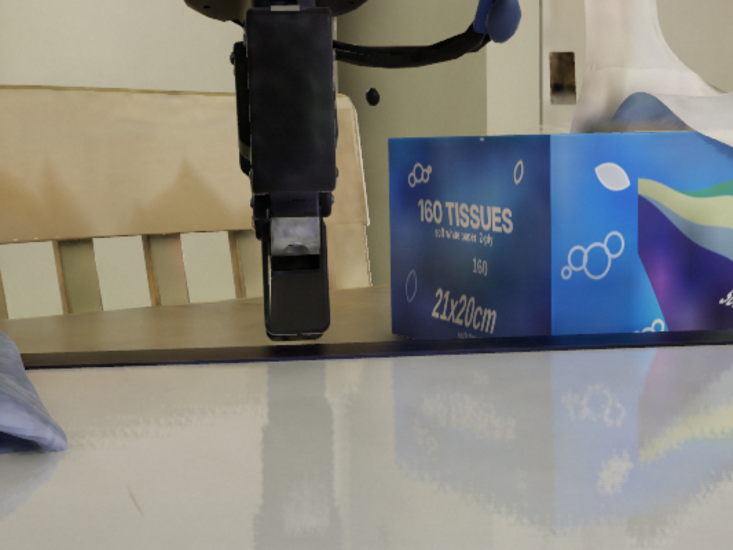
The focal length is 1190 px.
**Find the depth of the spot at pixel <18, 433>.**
11.7 in

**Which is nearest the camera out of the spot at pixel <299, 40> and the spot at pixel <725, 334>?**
The spot at pixel <299, 40>

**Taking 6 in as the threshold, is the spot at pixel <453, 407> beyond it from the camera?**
Yes

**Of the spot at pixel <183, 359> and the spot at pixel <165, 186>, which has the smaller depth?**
The spot at pixel <183, 359>

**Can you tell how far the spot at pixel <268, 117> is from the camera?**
14.8 in

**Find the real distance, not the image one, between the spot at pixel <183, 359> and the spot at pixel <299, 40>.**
4.9 in

